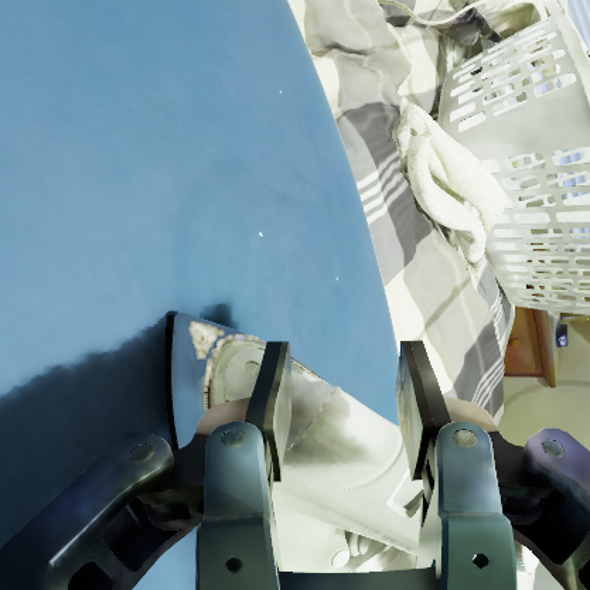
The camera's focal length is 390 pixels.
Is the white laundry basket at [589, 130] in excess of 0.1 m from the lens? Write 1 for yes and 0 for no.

1

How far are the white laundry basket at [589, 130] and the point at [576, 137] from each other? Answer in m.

0.019

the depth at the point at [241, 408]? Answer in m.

0.092

